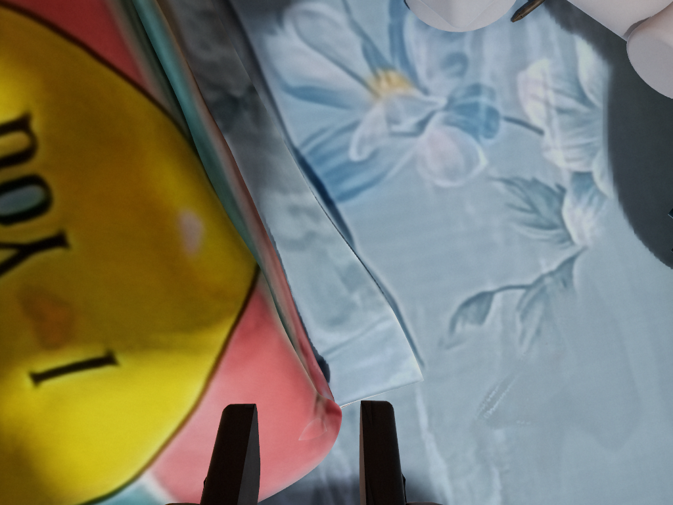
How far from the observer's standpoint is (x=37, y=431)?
0.403 m

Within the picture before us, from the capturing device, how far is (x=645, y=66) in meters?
0.384

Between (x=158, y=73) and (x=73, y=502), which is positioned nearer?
(x=158, y=73)

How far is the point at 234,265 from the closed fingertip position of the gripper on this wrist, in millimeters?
247

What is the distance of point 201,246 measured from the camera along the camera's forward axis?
37.6cm

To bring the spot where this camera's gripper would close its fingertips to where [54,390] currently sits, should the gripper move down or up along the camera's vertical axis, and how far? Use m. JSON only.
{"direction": "down", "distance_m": 0.039}

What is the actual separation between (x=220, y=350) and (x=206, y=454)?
6.9 centimetres

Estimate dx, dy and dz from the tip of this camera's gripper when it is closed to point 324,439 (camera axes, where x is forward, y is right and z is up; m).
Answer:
(0.302, -0.002, -0.080)

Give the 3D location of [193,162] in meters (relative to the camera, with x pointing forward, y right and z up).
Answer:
(0.390, -0.079, 0.050)

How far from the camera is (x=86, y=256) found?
372 mm

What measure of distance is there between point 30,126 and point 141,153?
2.19 inches

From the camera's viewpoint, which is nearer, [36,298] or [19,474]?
[36,298]

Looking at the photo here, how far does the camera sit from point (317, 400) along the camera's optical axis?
1.423ft

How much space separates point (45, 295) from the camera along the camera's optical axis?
0.380m

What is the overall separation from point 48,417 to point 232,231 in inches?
5.92

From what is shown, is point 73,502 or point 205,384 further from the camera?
point 73,502

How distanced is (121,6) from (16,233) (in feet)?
0.434

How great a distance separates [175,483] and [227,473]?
1.057 ft

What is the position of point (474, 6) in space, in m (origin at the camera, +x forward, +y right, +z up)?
(0.446, 0.087, 0.156)

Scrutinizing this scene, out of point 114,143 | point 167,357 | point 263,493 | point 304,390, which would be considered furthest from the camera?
point 263,493

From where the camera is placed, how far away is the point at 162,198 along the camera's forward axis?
36.4 cm

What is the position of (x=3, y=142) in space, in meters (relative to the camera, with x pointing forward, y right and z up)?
(0.357, -0.169, 0.056)

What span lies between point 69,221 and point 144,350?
80mm

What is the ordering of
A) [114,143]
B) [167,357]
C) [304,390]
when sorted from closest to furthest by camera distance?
[114,143] → [167,357] → [304,390]

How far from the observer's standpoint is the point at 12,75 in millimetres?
350

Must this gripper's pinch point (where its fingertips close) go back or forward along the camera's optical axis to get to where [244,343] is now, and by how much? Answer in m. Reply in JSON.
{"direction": "forward", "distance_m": 0.247}

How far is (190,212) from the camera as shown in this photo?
0.377 m
